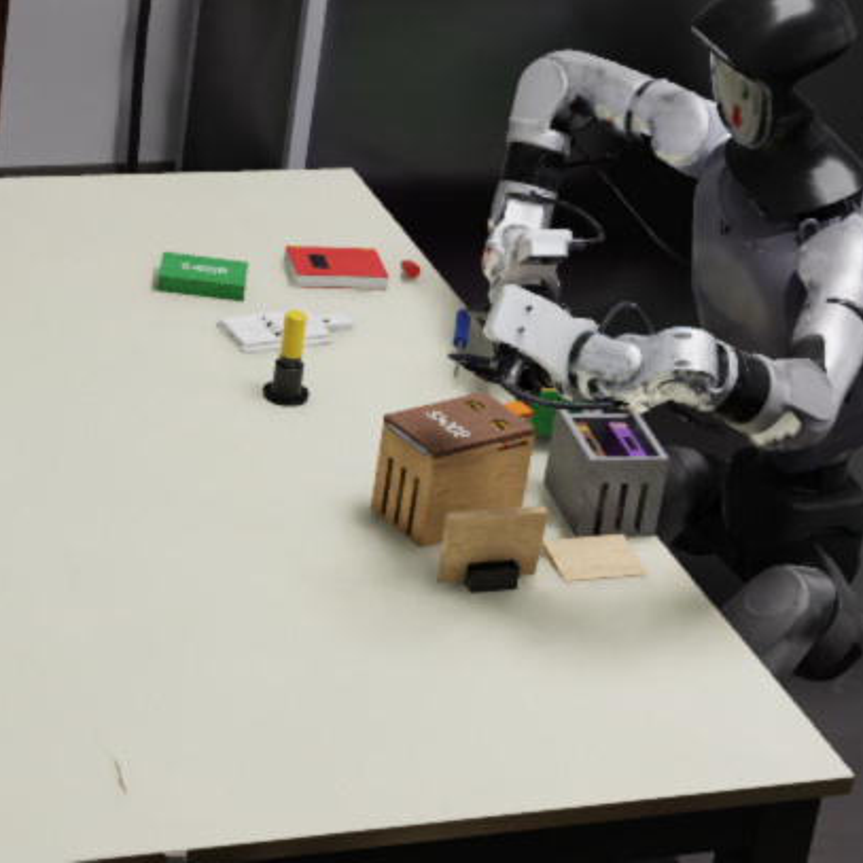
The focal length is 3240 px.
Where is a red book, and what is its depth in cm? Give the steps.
Location: (325, 270)
Opposite edges: (286, 266), (385, 269)
Apparent size = sqrt((385 - 286)^2 + (269 - 266)^2) = 99 px
Physical size ≈ 10.2 cm
Distance from the camera = focal length * physical size / apparent size = 3240 * 10.2 / 99 = 333.8 cm
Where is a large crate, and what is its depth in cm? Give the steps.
Location: (488, 456)
Opposite edges: (377, 458), (527, 480)
Apparent size = sqrt((527 - 377)^2 + (480 - 458)^2) = 152 px
Physical size ≈ 13.7 cm
Distance from the camera = focal length * physical size / apparent size = 3240 * 13.7 / 152 = 292.0 cm
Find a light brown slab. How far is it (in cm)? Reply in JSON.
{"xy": [590, 560], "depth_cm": 285.7}
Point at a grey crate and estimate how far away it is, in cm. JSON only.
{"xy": [579, 492], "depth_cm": 289.4}
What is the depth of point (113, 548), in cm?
277.5
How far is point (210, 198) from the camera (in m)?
3.47
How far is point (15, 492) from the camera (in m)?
2.84
